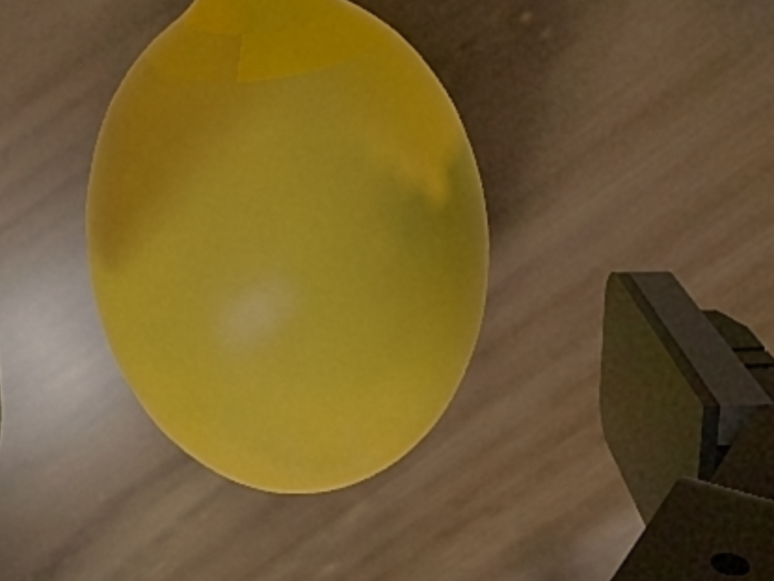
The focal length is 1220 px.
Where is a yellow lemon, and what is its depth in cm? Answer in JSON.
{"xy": [309, 311], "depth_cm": 15.3}
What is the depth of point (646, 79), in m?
0.209
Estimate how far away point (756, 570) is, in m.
0.077
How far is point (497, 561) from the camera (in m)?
0.232
